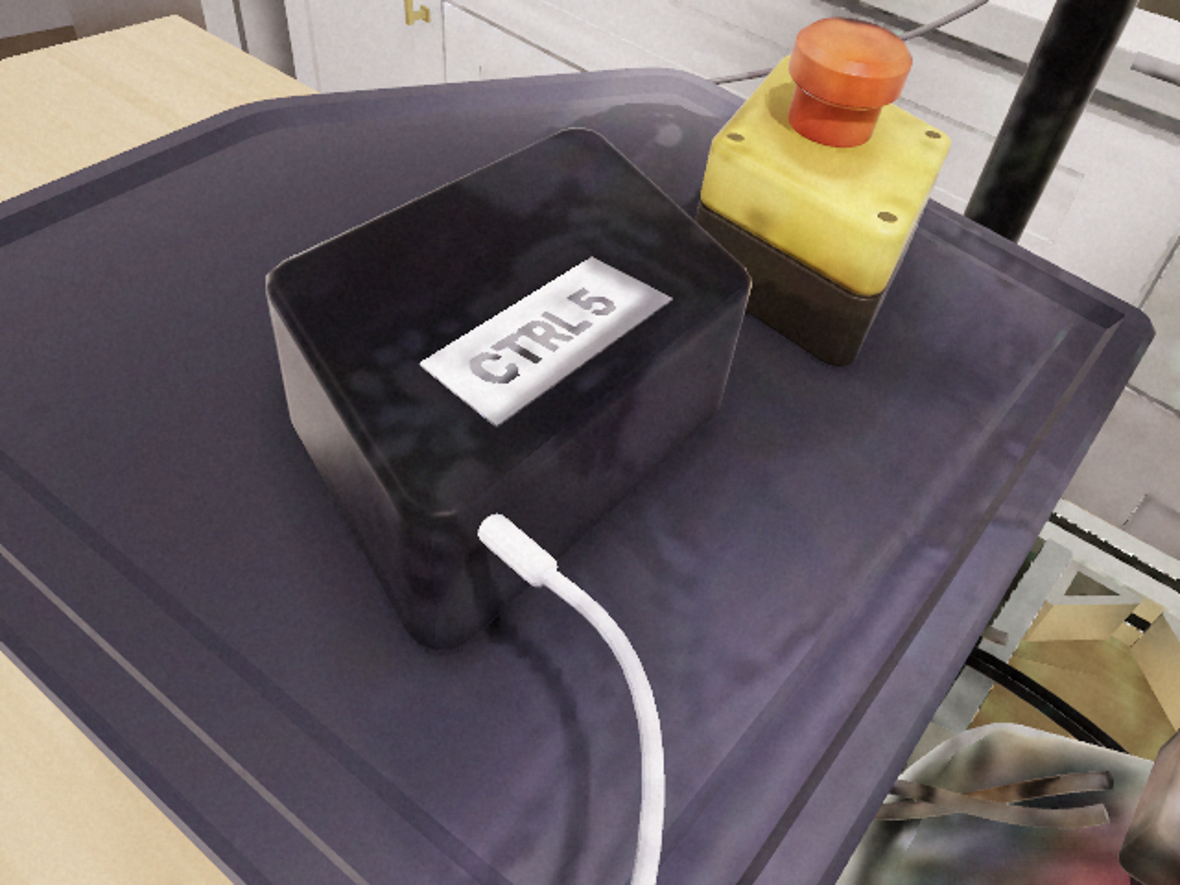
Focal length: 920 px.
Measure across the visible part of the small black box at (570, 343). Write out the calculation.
Actual size ~ 12.9 cm
Opposite edges: (322, 480), (731, 255)
Apparent size = sqrt((731 - 322)**2 + (480 - 255)**2) = 467 px
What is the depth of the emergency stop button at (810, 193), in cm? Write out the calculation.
Actual size ~ 10.3 cm
Opposite edges: (753, 314), (888, 30)
Apparent size = sqrt((888 - 753)**2 + (314 - 30)**2) = 314 px
Depth = focal length * actual size / apparent size = 920 * 10.3 / 314 = 30.2 cm
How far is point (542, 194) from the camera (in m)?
0.279
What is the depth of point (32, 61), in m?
0.842
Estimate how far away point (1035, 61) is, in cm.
42.7
